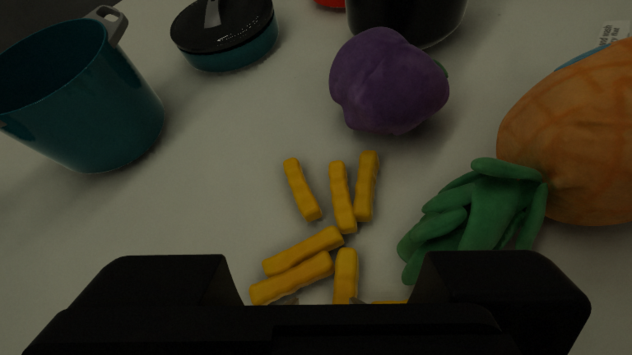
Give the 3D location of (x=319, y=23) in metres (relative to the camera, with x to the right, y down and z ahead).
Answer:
(0.004, -0.170, 0.332)

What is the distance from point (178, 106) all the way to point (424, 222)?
26.1 cm

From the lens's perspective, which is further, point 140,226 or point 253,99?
point 253,99

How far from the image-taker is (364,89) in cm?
19.2

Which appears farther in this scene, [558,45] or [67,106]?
[558,45]

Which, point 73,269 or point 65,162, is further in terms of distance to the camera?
point 65,162

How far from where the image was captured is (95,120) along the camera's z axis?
8.96 inches

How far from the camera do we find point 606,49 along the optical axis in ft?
0.45

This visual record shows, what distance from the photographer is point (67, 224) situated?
24.8 centimetres

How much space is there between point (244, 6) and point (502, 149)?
0.27 meters

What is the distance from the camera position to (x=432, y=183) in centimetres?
20.3

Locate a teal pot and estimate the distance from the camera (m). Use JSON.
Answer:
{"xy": [53, 115], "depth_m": 0.209}

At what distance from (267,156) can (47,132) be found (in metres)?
0.16

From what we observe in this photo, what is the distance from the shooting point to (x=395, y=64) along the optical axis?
18.6 centimetres

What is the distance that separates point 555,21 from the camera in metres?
0.26

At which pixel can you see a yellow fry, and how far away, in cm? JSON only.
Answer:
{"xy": [350, 278], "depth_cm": 16.9}

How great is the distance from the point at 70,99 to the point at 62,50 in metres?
0.11

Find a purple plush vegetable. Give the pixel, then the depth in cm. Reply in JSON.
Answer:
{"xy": [363, 72], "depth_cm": 19.3}

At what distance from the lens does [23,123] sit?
207mm

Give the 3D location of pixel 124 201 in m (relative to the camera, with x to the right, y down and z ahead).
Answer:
(-0.158, 0.020, 0.249)
